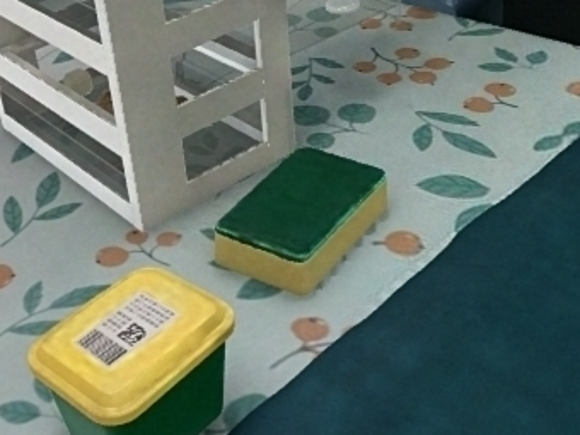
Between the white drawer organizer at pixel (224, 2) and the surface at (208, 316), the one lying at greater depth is the white drawer organizer at pixel (224, 2).
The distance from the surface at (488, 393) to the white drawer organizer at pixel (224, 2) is 29.0 centimeters.
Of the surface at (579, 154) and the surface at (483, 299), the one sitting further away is the surface at (579, 154).
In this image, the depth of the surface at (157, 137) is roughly 63.3 centimeters.
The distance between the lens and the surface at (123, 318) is 48.2 centimeters.
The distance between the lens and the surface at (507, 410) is 52.6 centimeters.
